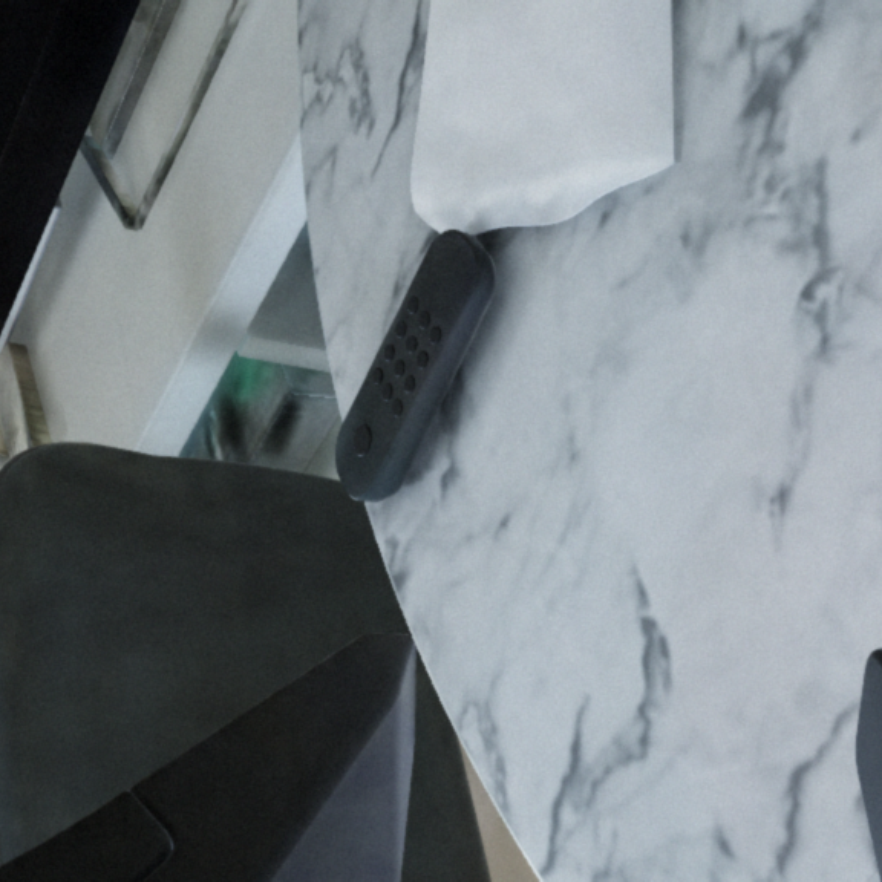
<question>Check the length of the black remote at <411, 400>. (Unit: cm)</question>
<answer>11.0cm</answer>
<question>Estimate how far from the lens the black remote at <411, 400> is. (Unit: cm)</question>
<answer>49.5cm</answer>
